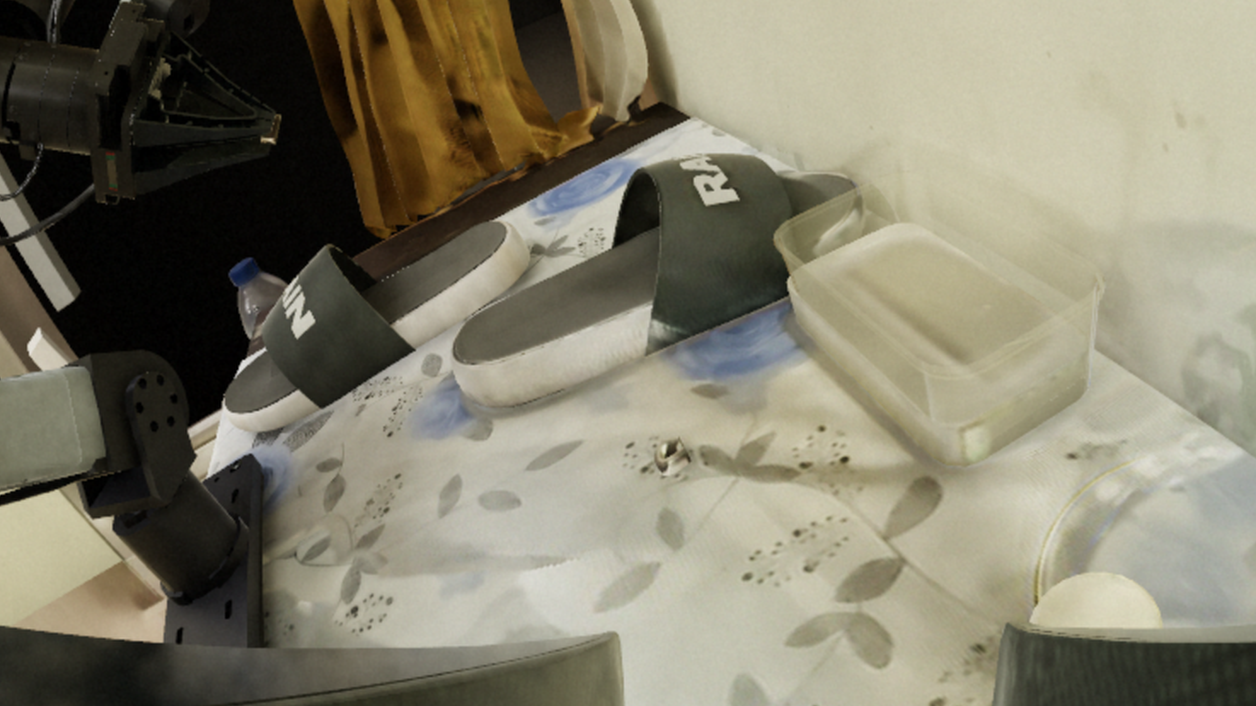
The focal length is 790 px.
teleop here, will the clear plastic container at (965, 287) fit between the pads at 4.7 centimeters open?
No
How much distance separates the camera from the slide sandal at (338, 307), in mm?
522 millimeters
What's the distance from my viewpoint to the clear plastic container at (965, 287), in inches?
15.2 inches
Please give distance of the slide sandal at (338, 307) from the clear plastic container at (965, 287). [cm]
42.7 centimeters
